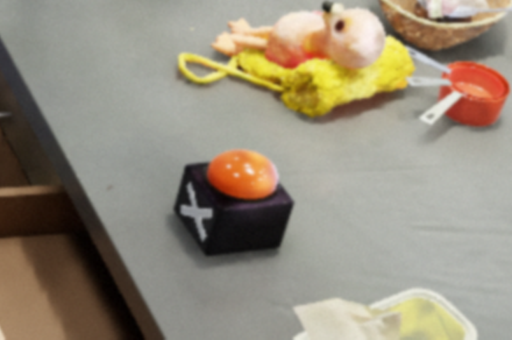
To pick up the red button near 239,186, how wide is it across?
approx. 0.15 m
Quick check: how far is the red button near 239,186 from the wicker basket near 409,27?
approx. 0.59 m
